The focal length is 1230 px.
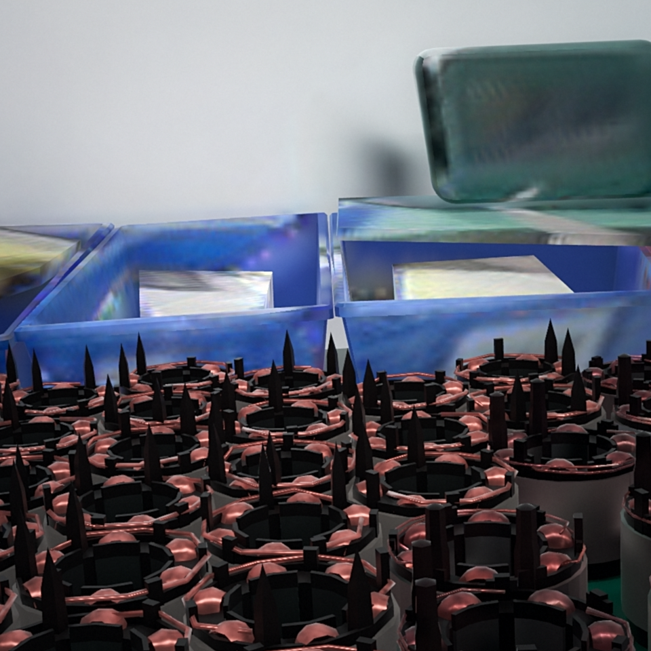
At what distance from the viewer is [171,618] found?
0.266 metres

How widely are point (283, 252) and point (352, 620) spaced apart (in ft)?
1.420

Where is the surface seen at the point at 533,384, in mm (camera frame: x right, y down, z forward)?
(67, 19, 393)

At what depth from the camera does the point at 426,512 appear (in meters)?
0.284

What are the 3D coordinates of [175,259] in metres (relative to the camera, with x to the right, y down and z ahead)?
(-0.083, -0.037, 0.680)

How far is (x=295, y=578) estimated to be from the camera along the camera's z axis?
29.1 centimetres

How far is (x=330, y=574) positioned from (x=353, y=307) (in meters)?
0.257

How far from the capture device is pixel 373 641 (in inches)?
9.69

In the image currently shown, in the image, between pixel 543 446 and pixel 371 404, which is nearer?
pixel 543 446

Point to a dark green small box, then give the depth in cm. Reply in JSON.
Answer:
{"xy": [526, 105], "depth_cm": 60.9}

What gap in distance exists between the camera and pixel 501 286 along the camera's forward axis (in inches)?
23.46

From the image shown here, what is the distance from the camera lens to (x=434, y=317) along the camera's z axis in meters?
0.537

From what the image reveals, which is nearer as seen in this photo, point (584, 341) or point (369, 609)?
point (369, 609)

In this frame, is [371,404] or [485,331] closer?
[371,404]

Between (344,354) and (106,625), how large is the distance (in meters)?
0.423

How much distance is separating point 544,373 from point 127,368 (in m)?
0.164

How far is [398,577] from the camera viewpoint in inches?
11.55

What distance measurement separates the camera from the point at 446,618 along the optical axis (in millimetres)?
268
